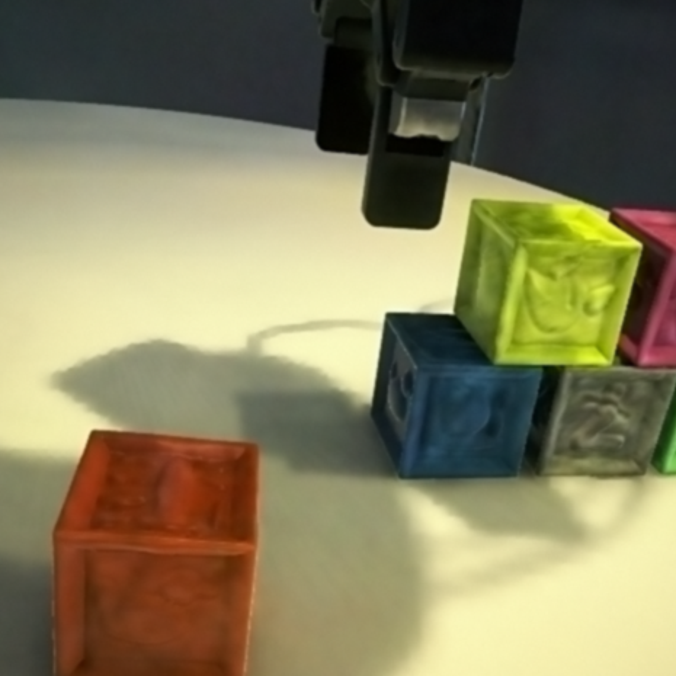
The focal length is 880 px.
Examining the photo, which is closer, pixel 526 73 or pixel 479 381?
pixel 479 381

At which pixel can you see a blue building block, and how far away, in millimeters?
(463, 428), 365 millimeters

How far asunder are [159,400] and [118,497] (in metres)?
0.159

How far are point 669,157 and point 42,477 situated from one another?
122.0 cm

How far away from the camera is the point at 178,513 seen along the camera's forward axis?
0.802 feet

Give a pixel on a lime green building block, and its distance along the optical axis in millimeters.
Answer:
(519, 268), 339 millimeters

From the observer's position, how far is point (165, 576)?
9.41 inches

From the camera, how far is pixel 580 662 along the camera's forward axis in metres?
0.285

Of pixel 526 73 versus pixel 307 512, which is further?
pixel 526 73

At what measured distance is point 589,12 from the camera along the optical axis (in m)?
1.215

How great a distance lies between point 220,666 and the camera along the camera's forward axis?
9.95 inches

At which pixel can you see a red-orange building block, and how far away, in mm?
(166, 579), 239 mm

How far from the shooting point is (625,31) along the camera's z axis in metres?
1.238

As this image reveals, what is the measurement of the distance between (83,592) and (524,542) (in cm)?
17.3

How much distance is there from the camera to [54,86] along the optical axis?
1130 mm

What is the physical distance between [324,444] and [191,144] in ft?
1.856

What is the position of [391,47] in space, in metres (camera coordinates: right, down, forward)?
(0.013, -0.072, 0.217)

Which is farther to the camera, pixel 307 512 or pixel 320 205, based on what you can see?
pixel 320 205

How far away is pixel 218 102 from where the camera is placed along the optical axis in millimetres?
1179

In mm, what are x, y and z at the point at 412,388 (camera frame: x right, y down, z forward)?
(31, 21, 365)
